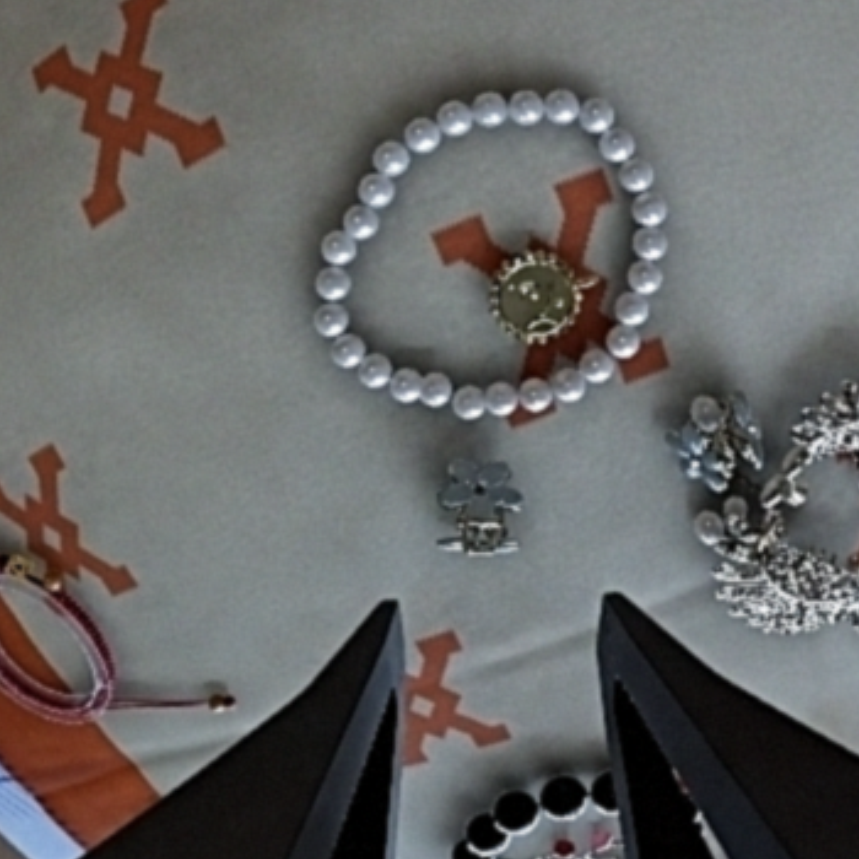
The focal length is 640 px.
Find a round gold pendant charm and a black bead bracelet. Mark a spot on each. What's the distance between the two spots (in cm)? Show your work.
Round gold pendant charm: at (543, 285), depth ≈ 13.0 cm
Black bead bracelet: at (506, 816), depth ≈ 17.9 cm
Difference in the image plane ≈ 15.1 cm
Depth difference = 17.9 - 13.0 = 4.9 cm
Distance = √(difference in the image plane² + depth difference²) = √(15.1² + 4.9²) = 15.9 cm
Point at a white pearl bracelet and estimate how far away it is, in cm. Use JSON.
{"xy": [654, 212], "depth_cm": 12.1}
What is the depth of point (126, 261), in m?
0.130
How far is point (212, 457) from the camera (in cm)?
14.8
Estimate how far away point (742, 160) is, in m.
0.123
